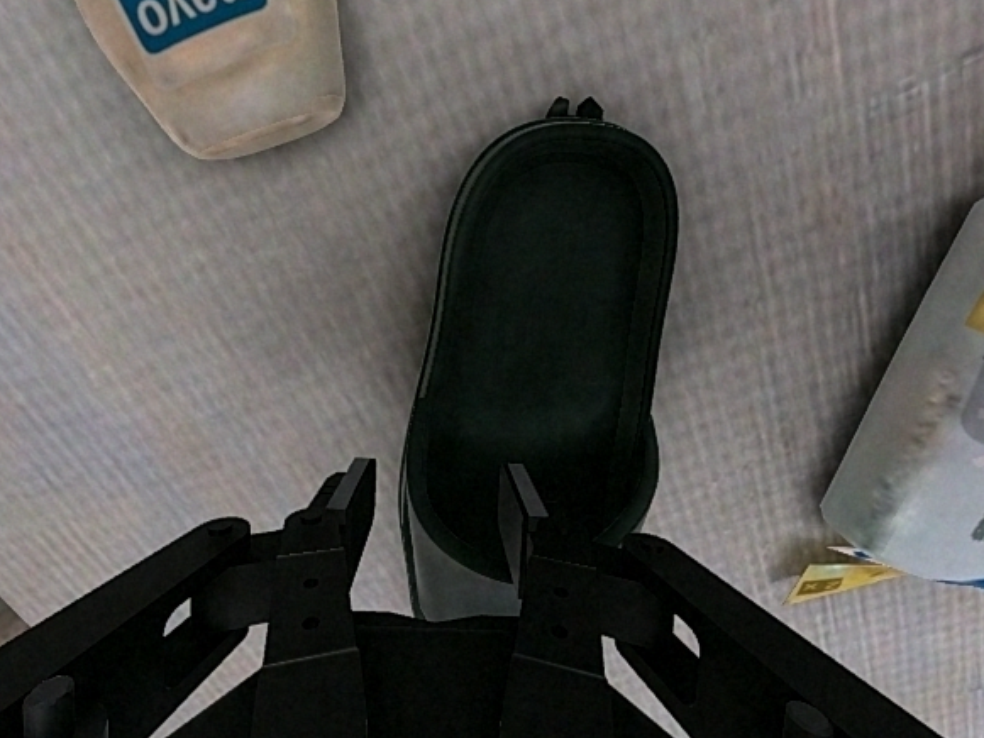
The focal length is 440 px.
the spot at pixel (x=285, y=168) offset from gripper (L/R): 6 cm left.
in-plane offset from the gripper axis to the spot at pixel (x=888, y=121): 18 cm right, 13 cm up.
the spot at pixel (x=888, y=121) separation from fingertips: 23 cm.
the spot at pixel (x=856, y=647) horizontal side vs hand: Right.
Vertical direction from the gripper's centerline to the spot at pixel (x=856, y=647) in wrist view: Down.
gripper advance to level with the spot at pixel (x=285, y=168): 5 cm.
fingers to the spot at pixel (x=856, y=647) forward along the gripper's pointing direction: 12 cm.
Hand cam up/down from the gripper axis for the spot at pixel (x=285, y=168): Up.
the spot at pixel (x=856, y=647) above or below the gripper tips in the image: Below.
